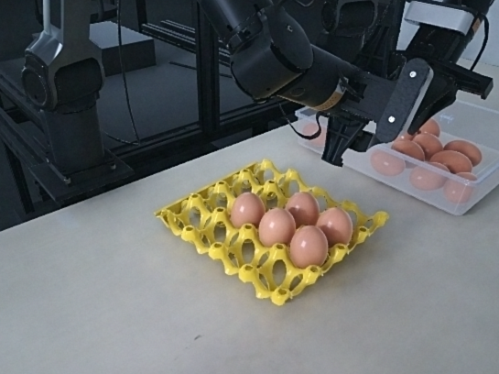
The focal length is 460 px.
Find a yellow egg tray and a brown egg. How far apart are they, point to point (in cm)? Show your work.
Yellow egg tray: at (277, 294), depth: about 45.0 cm
Brown egg: at (310, 253), depth: about 48.7 cm
Offset across the image: about 5.4 cm
Depth offset = 48.7 - 45.0 = 3.7 cm
Distance = sqrt(offset across the image^2 + depth offset^2) = sqrt(5.4^2 + 3.7^2) = 6.5 cm
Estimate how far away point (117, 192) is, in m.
0.69
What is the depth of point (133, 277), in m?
0.54
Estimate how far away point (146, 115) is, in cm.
94.4
